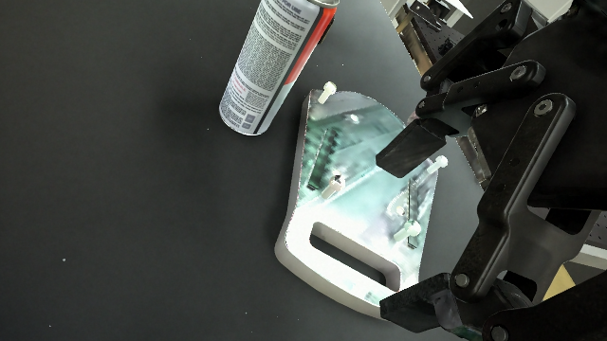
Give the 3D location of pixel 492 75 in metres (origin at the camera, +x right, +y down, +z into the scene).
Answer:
(0.075, -0.038, 0.128)

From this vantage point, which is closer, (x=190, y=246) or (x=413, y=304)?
(x=413, y=304)

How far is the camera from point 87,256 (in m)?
0.19

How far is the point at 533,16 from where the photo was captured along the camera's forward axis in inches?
5.63

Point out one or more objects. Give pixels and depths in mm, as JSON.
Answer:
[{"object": "mounting plate", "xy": [397, 217], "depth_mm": 317}]

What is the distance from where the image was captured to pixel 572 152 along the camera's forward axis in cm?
9.2

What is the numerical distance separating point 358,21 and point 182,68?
450mm

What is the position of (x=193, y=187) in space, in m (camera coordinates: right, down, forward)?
(-0.086, 0.013, 0.254)

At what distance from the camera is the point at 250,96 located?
0.905 feet

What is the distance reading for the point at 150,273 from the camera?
20.3 cm

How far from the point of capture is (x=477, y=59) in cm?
16.9

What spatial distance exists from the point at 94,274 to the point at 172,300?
47mm

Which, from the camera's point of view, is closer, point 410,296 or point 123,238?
point 410,296

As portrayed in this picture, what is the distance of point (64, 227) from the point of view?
0.642ft

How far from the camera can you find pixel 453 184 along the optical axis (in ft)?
1.47

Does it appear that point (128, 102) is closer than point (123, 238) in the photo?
No

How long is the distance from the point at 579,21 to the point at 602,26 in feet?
0.04

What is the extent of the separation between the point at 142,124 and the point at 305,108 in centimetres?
17.1
